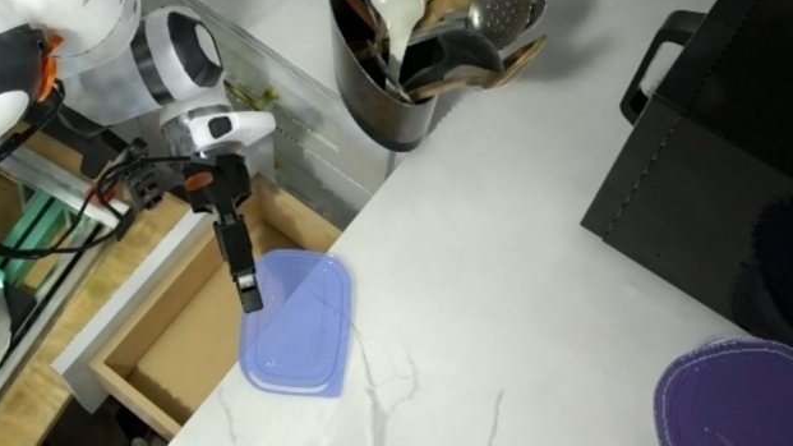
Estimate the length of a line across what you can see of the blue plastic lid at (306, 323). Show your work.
Physical span ≈ 12.0 cm
Opposite edges: (241, 317), (349, 328)
Span in the image = sqrt((349 - 241)^2 + (328 - 317)^2) = 109 px
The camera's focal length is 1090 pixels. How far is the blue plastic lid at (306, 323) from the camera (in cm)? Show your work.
Depth = focal length * physical span / span in the image = 1090 * 12.0 / 109 = 120.0 cm
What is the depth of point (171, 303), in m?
1.372
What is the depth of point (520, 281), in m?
1.233
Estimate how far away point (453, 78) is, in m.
1.127
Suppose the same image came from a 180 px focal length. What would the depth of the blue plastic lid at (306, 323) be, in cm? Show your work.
Depth = focal length * physical span / span in the image = 180 * 12.0 / 109 = 19.8 cm
